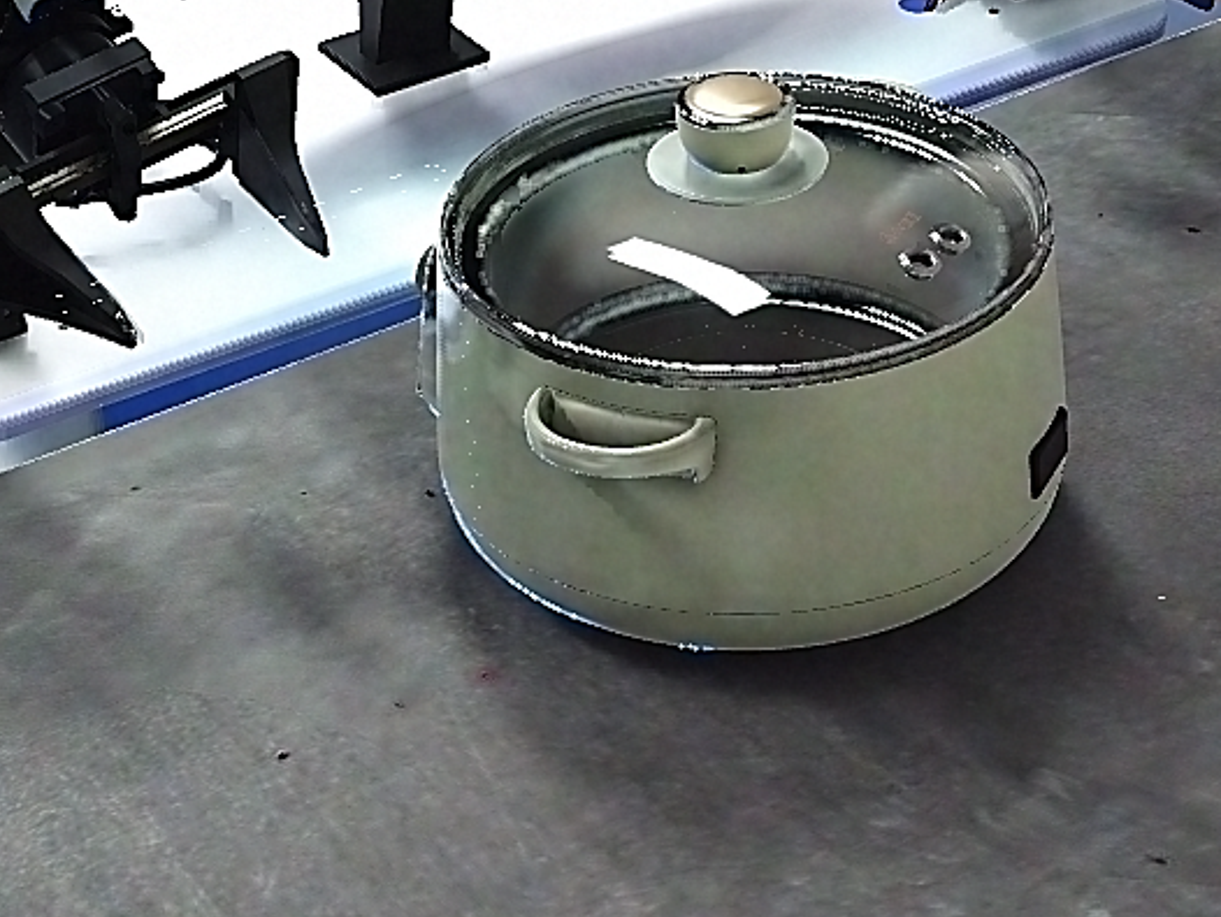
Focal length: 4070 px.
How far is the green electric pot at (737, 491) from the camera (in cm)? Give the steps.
Real span: about 24.2 cm
Edges: (436, 443), (1067, 435)
Span in pixels = sqrt((1067 - 436)^2 + (443 - 435)^2) = 631 px
Depth = focal length * real span / span in pixels = 4070 * 24.2 / 631 = 156.1 cm
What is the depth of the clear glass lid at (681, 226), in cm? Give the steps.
Real span: about 23.5 cm
Edges: (439, 226), (1051, 226)
Span in pixels = 1051 - 439 = 612 px
Depth = focal length * real span / span in pixels = 4070 * 23.5 / 612 = 156.3 cm
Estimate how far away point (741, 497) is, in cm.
149.5
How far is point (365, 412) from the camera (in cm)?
173.5
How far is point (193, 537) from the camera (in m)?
1.659
